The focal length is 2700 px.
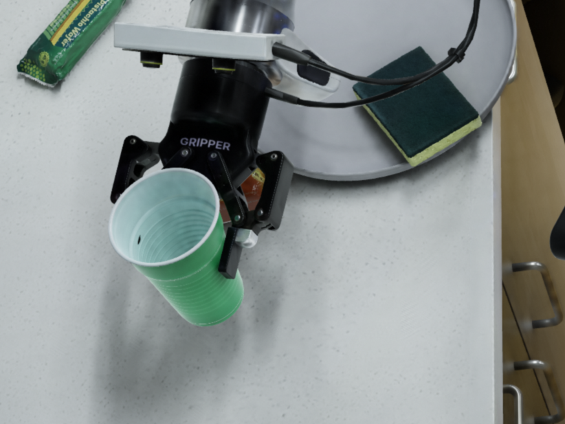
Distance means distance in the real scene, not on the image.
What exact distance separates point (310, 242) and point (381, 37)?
0.217m

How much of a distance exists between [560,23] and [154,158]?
972 mm

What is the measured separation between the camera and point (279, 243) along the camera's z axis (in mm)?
2297

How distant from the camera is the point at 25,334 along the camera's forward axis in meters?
2.313

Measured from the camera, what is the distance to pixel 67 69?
8.087 feet

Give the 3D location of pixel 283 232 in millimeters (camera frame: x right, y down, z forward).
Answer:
(1, 18, 2303)

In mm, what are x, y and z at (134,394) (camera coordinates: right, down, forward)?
(-123, 152, 2247)

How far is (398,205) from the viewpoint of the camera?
7.503ft

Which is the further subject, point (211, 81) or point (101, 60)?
point (101, 60)

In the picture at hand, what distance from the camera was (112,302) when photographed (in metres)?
2.308

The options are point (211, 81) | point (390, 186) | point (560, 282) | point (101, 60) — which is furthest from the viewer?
point (560, 282)

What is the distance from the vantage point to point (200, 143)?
2.172 meters

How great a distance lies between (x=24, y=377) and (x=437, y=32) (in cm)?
47.2

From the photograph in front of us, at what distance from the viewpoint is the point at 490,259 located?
223.0 centimetres

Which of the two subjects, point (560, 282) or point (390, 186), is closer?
point (390, 186)

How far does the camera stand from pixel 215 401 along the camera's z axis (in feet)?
7.288

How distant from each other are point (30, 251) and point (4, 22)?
0.271 m
